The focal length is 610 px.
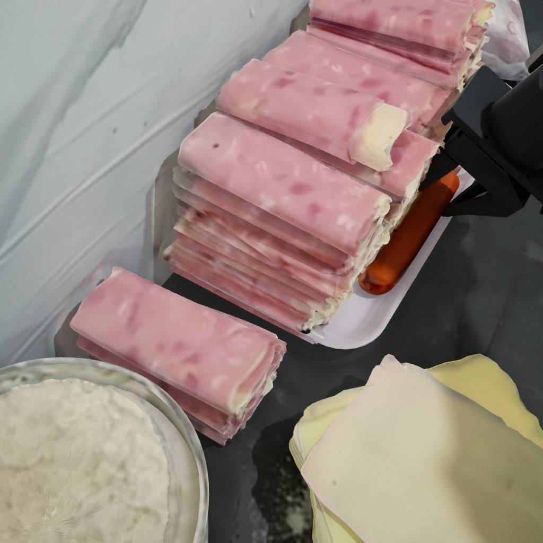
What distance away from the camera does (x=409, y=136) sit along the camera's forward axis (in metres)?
0.422

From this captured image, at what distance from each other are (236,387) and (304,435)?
57 mm

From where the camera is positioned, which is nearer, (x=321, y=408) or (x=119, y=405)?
(x=119, y=405)

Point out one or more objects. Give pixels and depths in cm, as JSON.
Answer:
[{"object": "pink folded meat", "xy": [299, 97], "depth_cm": 40.6}]

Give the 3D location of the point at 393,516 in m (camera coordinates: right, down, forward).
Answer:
(0.070, 0.141, 0.349)

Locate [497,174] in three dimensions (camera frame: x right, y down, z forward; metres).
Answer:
(0.158, -0.068, 0.427)

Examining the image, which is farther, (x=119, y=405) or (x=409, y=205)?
(x=409, y=205)

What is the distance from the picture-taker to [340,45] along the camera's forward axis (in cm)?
47.7

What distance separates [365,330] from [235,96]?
194mm

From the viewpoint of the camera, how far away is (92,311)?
386 millimetres

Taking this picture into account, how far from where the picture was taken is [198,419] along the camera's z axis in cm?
41.2

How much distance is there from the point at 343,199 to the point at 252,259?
3.27 inches

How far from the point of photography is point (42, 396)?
0.349m

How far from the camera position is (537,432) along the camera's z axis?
0.384m

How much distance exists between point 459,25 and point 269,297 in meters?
0.246

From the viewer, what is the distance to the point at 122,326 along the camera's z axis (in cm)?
38.1

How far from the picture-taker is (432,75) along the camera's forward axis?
0.457 m

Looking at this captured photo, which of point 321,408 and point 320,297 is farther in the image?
point 320,297
